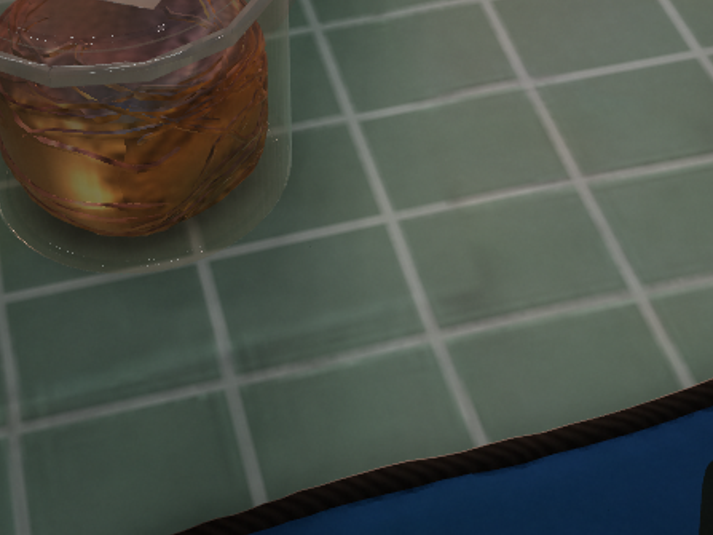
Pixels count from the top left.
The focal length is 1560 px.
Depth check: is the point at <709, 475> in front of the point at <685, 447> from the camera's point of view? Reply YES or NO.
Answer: YES.
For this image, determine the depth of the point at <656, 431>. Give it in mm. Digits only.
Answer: 325
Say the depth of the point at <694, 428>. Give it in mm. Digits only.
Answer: 324
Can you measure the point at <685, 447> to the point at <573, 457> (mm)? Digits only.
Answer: 23
